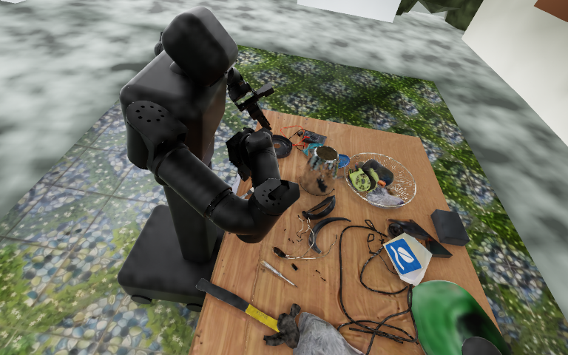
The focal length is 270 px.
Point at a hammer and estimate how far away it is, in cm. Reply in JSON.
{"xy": [285, 336], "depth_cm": 74.7}
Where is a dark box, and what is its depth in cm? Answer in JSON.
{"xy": [451, 223], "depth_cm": 109.2}
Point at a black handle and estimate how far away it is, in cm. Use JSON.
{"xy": [333, 199], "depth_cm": 112.8}
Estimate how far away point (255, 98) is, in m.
1.183
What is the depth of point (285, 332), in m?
0.756
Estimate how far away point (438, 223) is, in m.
1.105
